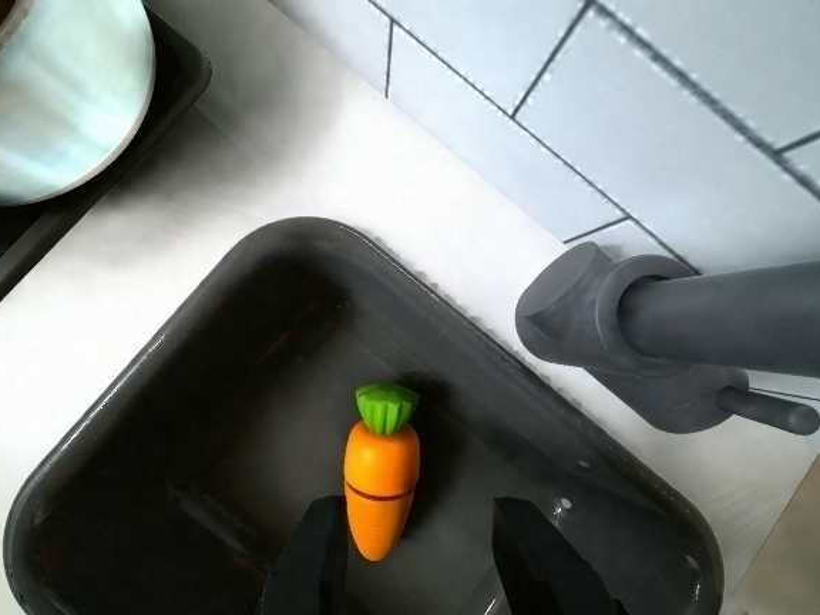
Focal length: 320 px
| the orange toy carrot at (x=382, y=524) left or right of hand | left |
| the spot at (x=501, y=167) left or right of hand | right |
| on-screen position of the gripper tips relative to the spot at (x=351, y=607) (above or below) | above |
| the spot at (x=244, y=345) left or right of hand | left |
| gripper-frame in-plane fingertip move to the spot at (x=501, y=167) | right by 32 mm, up by 127 mm |
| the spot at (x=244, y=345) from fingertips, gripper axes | left by 84 mm, up by 49 mm, forward by 53 mm |
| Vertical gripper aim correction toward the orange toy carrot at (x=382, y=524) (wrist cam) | down |
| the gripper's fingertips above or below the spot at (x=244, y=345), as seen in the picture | below |
